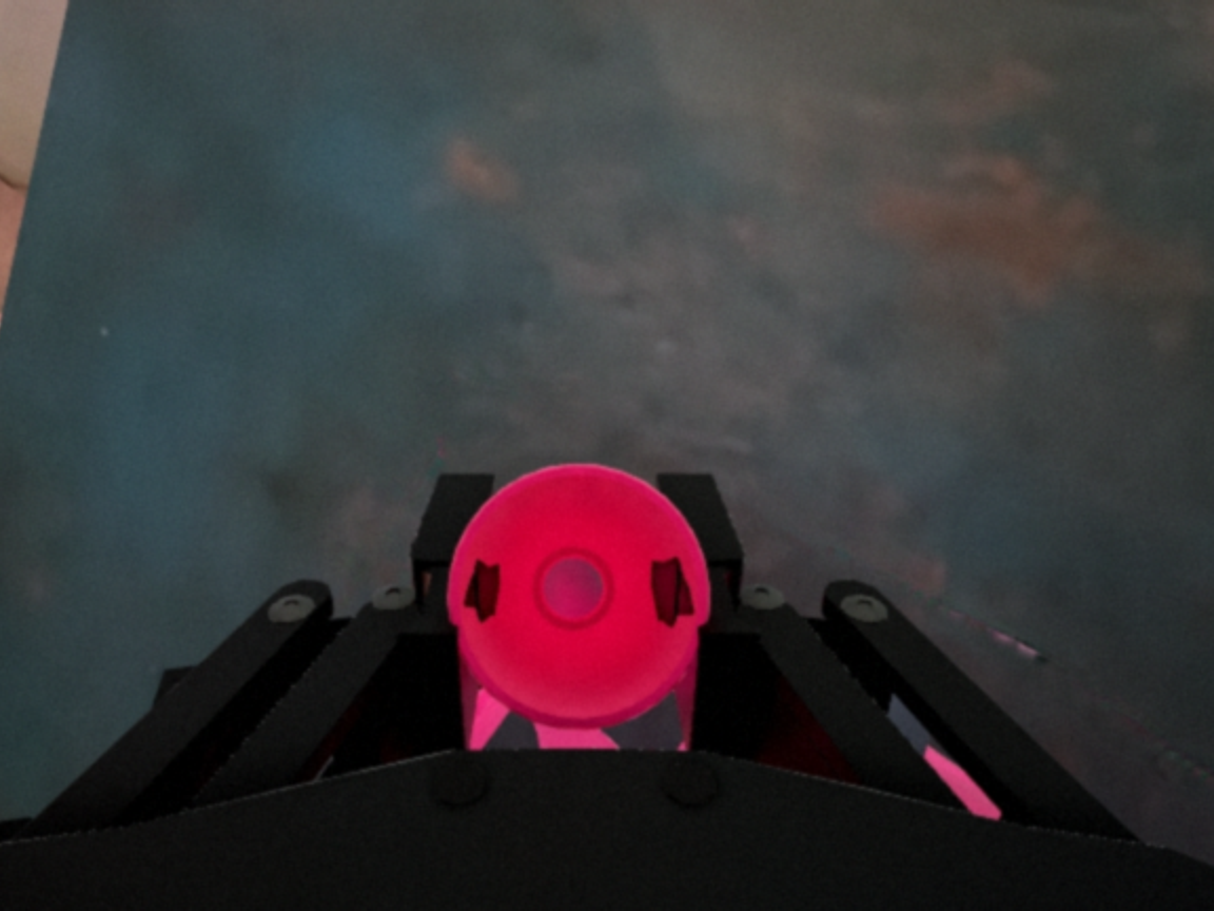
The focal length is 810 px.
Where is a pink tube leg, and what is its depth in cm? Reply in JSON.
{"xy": [570, 671], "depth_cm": 11.4}
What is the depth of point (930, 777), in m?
0.063
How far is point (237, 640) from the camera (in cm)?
7.8
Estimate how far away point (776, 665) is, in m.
0.074
